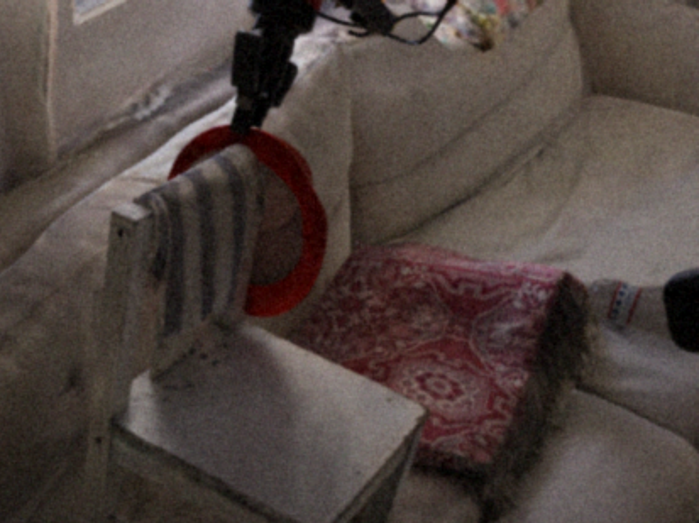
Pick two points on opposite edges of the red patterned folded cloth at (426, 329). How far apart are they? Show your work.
Physical span ≈ 38.9 cm
Edges: (335, 275), (563, 411)
Span in the image = √((563 - 335)² + (411 - 275)²) = 265 px
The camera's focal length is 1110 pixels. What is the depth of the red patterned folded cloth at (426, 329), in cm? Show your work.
Depth = focal length × physical span / span in the image = 1110 × 38.9 / 265 = 162.9 cm
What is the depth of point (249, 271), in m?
1.33
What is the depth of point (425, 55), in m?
1.93
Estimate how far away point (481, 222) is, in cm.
201.1
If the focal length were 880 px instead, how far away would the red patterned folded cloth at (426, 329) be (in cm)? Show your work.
Depth = focal length × physical span / span in the image = 880 × 38.9 / 265 = 129.2 cm
